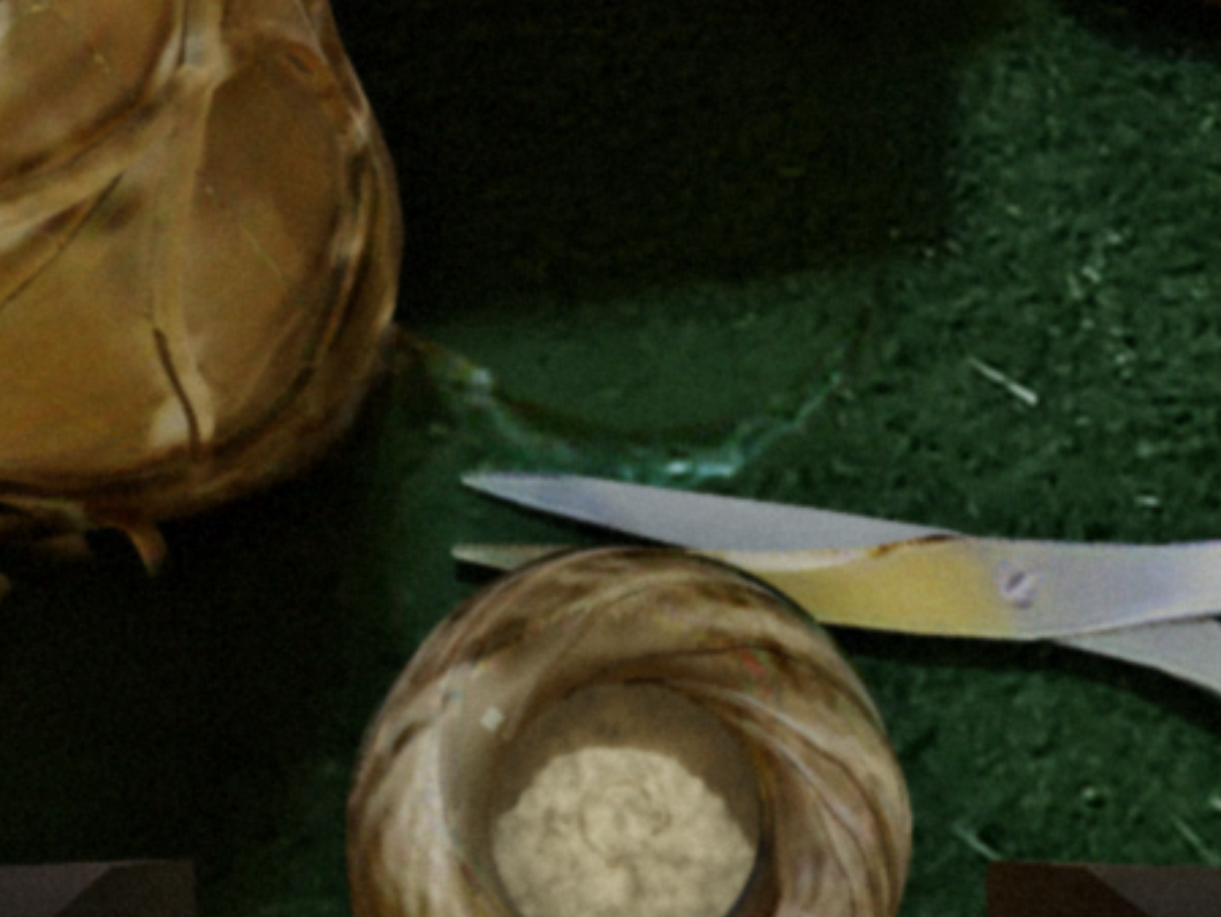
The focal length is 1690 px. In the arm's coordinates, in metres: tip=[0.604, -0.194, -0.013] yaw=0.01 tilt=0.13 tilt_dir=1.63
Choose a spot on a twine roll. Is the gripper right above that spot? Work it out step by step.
Twine roll: at (712, 790)
Spot straight below the gripper: (586, 854)
Gap right in the image ≈ 0.015 m
Gap up in the image ≈ 0.008 m
Image right, in the arm's axes = (cos(yaw), sin(yaw)) = (cos(0.01), sin(0.01)) = (1.000, 0.010)
Image up, in the arm's axes = (-sin(yaw), cos(yaw)) = (-0.010, 1.000)
Move = gap right × image right + gap up × image up = 0.015 × (1.000, 0.010) + 0.008 × (-0.010, 1.000) = (0.015, 0.008) m
Target = tip + move = (0.604, -0.194) + (0.015, 0.008) = (0.619, -0.186) m
Length of the move = √(0.015² + 0.008²) = 0.017 m
Lined up (within 0.02 m)? 0.017 < 0.02, so yes
